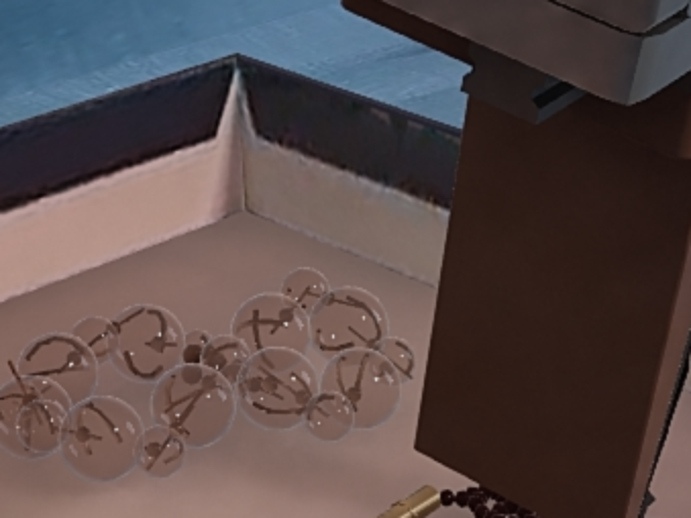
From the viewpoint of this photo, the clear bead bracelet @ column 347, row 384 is 324 millimeters away.
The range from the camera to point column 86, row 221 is 387 millimeters.
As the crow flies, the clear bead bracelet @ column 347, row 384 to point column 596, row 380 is 97 millimeters.
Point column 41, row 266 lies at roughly 383 millimeters from the camera.
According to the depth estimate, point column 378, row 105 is 376 millimeters from the camera.
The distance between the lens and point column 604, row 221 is 221 millimeters.
